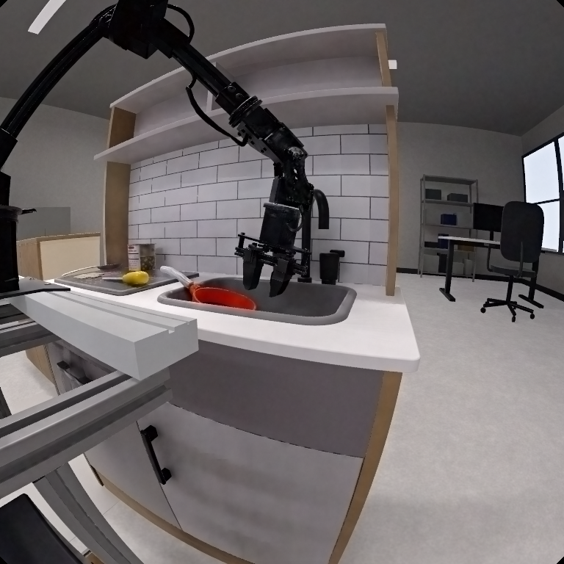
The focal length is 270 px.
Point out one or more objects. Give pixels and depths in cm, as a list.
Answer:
- toy knife [136, 280]: 36.2 cm
- cupboard door [283, 494]: 23.9 cm
- toy food can [145, 261]: 52.7 cm
- tap knob [326, 266]: 40.9 cm

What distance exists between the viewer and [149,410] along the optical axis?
0.115m

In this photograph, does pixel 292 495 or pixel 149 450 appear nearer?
pixel 292 495

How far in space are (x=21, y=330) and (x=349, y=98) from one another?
17.69 inches

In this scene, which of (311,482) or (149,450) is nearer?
(311,482)

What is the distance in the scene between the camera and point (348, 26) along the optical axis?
28.9 centimetres

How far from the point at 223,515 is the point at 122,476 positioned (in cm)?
29.1

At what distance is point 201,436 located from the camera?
264 millimetres

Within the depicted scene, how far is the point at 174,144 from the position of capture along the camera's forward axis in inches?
19.18

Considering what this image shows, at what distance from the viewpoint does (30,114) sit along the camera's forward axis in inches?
6.28

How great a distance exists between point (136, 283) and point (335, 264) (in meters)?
0.307

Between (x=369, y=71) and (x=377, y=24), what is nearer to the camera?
(x=377, y=24)

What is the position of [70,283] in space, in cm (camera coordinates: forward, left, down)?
(39.1, 38.5, 0.3)

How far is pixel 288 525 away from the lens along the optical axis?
251 millimetres

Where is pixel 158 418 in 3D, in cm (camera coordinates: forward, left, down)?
(28.9, 15.7, 17.2)

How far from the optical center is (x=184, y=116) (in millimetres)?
513

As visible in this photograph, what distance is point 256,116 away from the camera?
26.4cm

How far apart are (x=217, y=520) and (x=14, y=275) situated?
0.442 metres
